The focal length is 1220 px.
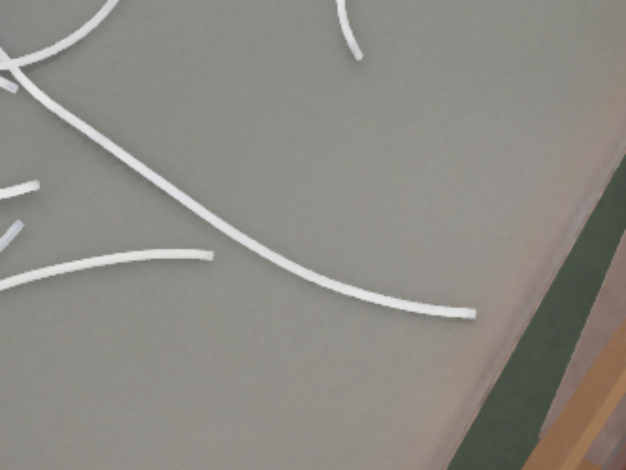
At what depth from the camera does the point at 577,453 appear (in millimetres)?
620

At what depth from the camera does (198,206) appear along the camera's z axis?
59.0cm

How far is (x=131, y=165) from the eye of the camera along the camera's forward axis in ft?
1.963

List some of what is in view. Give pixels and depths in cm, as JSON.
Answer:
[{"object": "long thin white strip", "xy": [159, 182], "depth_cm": 59.4}]

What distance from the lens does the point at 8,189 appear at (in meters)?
0.576

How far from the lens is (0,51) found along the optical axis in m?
0.631
